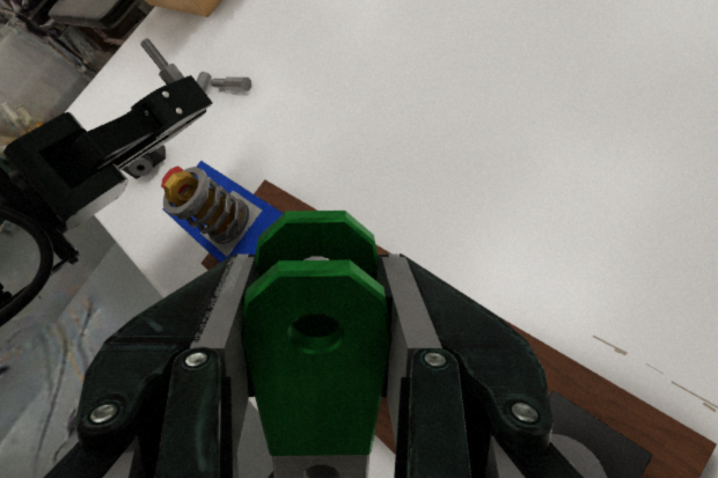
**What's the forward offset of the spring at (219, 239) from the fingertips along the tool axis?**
139 mm

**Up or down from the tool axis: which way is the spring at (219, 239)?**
down

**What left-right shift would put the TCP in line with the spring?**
left by 60 mm

